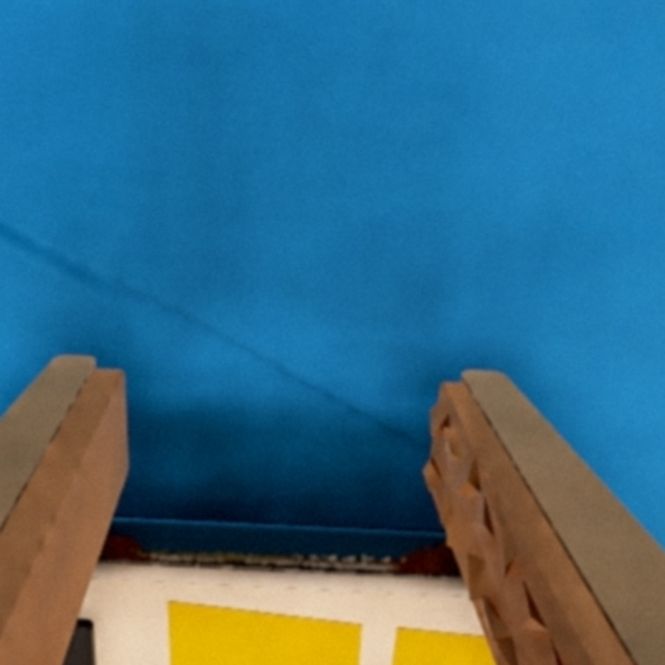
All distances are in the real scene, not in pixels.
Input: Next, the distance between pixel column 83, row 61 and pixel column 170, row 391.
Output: Approximately 4.0cm.
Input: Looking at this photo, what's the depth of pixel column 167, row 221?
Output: Approximately 6.6cm.
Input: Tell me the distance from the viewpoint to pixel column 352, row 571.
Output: Approximately 6.5cm.
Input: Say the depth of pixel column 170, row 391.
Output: Approximately 7.6cm.
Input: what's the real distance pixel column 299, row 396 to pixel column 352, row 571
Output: Approximately 2.1cm.
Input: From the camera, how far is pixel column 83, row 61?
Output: Approximately 5.8cm.
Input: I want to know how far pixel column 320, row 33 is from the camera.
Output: Approximately 6.0cm.
